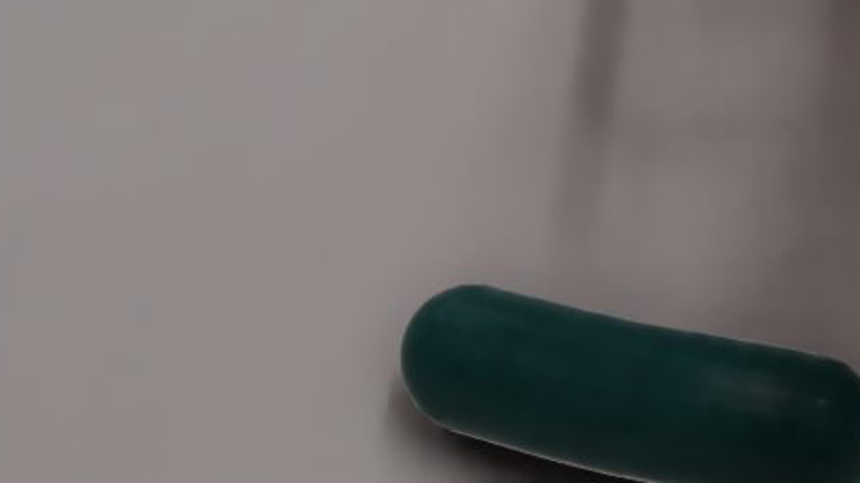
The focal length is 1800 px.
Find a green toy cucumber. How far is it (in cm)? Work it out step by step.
Position in the image: (614, 387)
Endpoints: (624, 477), (655, 324)
Apparent size = √((655 - 624)² + (477 - 324)²) = 156 px
Real size ≈ 2.3 cm
Distance from the camera = focal length · real size / apparent size = 1800 · 2.3 / 156 = 26.5 cm
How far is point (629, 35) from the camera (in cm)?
34.7
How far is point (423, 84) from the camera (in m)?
0.343
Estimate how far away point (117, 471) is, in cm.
29.1
